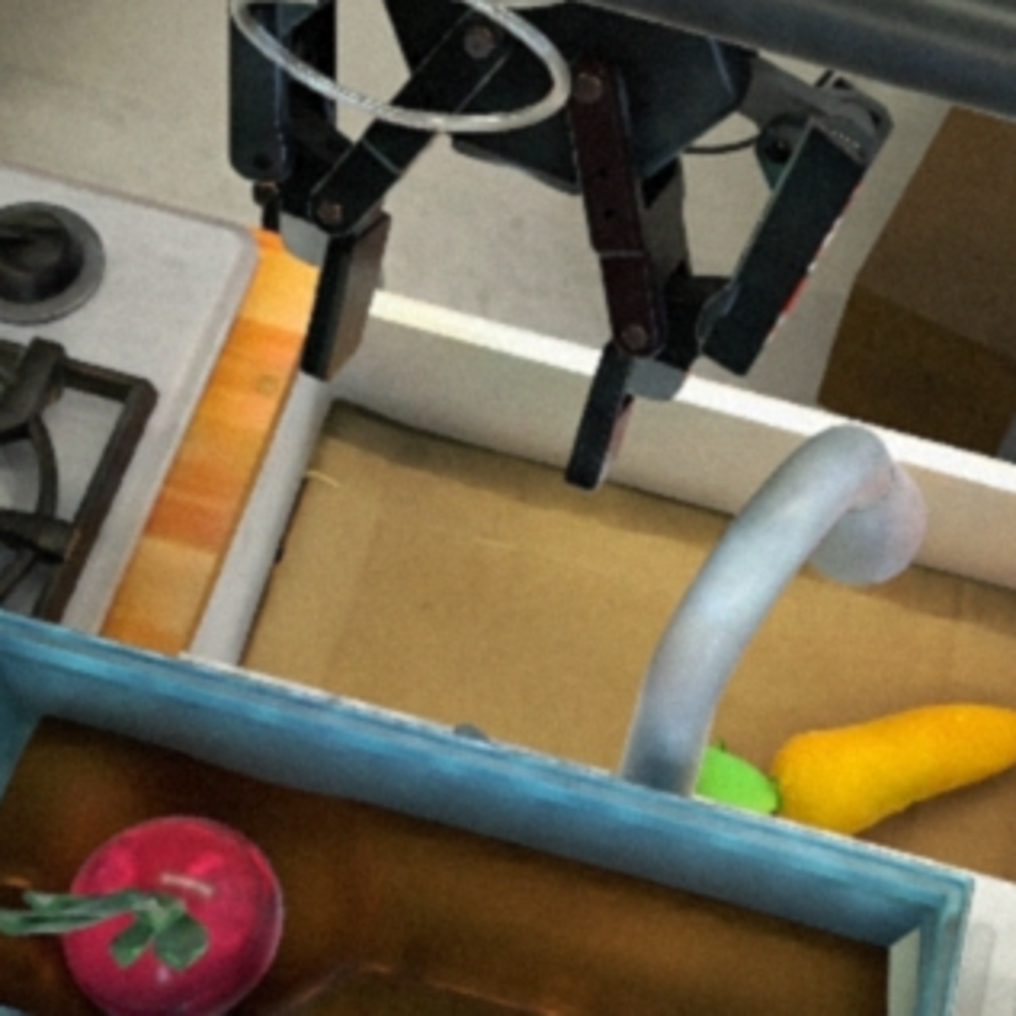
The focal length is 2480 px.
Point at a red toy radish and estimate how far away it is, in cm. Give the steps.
Location: (142, 889)
Edges: (77, 980), (269, 862)
Span in the image = sqrt((269 - 77)^2 + (980 - 862)^2) = 225 px
Actual span ≈ 5.3 cm
Depth = focal length * actual span / span in the image = 2480 * 5.3 / 225 = 58.4 cm
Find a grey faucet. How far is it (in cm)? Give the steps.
Location: (850, 536)
Edges: (625, 748), (893, 461)
Span in the image = sqrt((893 - 625)^2 + (748 - 461)^2) = 393 px
Actual span ≈ 10.1 cm
Depth = focal length * actual span / span in the image = 2480 * 10.1 / 393 = 63.7 cm
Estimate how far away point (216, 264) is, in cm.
86.1
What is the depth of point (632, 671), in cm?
91.1
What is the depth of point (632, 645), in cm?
91.5
